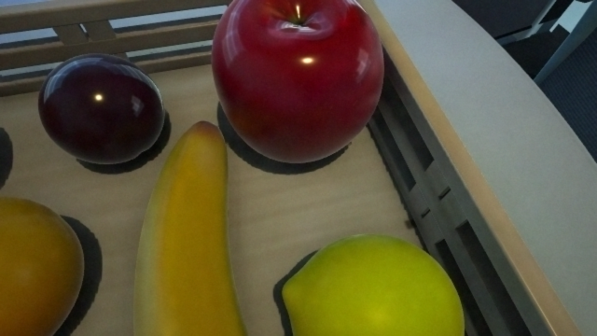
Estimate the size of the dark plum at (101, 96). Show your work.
Physical size ≈ 4.9 cm
Endpoints: (101, 53), (101, 164)
Apparent size = 164 − 53 = 111 px
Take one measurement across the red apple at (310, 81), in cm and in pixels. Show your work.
Physical size ≈ 6.8 cm
Endpoints: (214, 81), (383, 81)
Apparent size = 383 − 214 = 169 px
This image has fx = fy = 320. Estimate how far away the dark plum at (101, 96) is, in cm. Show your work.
Depth = focal length × physical size / apparent size = 320 × 4.9 / 111 = 14.1 cm
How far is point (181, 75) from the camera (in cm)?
20.1
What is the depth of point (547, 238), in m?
0.16
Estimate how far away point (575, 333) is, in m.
0.09
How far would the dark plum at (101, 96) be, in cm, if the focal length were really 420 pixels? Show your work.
Depth = focal length × physical size / apparent size = 420 × 4.9 / 111 = 18.5 cm
